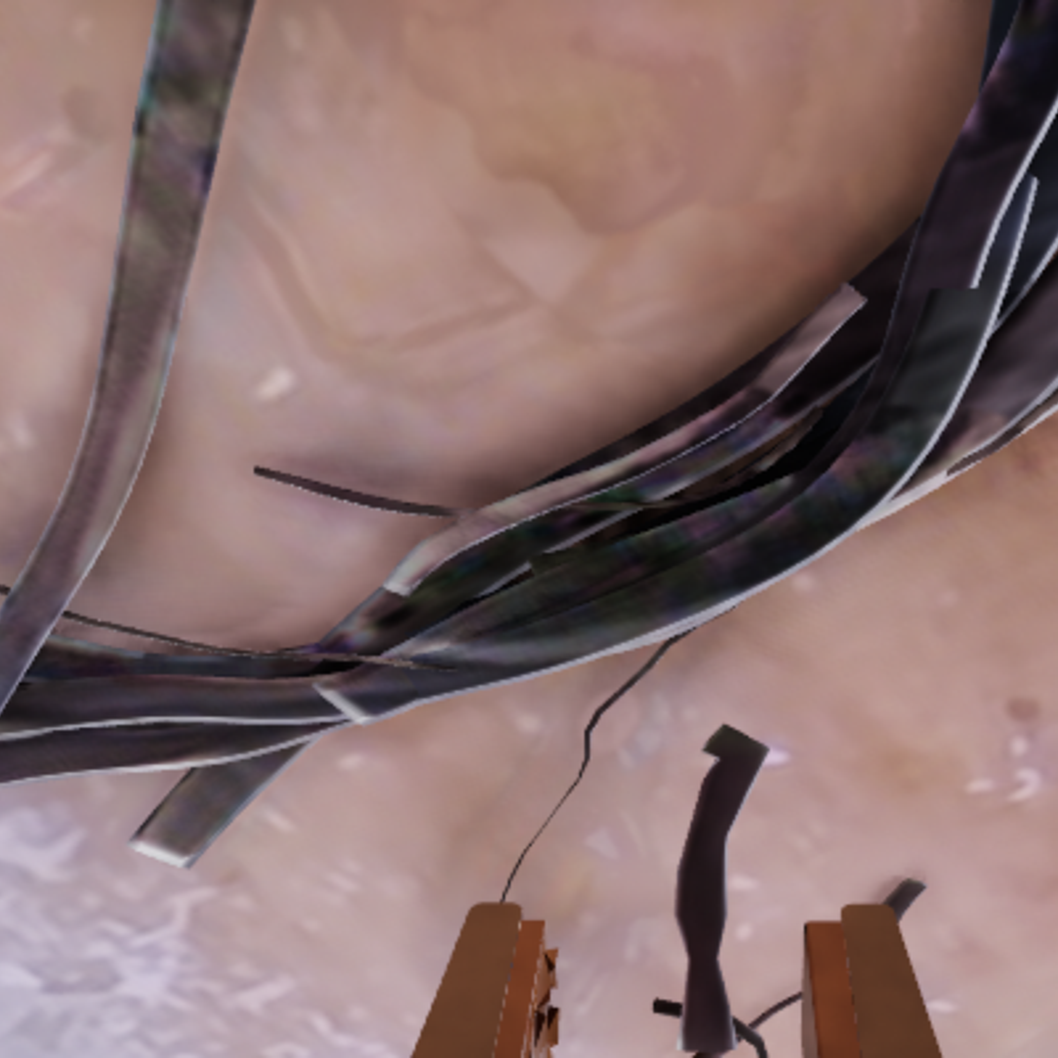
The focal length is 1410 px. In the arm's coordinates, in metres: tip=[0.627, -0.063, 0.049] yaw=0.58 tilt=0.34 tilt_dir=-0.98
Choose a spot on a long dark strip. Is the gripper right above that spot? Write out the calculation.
Long dark strip: pixel (197, 78)
Going straight down, the gripper lands at: (689, 321)
Error right in the picture ≈ -0.059 m
Error up in the picture ≈ 0.035 m
Picture right, in the arm's axes = (cos(yaw), sin(yaw)) = (cos(0.58), sin(0.58)) = (0.836, 0.548)
Picture up, in the arm's axes = (-sin(yaw), cos(yaw)) = (-0.548, 0.836)
Move = error right × picture right + error up × picture up = -0.059 × (0.836, 0.548) + 0.035 × (-0.548, 0.836) = (-0.069, -0.003) m
Goal = tip + move = (0.627, -0.063) + (-0.069, -0.003) = (0.558, -0.066) m
Distance to move = √((-0.069)² + (-0.003)²) = 0.069 m
Lined up (within 0.02 m)? 0.069 ≥ 0.02, so no
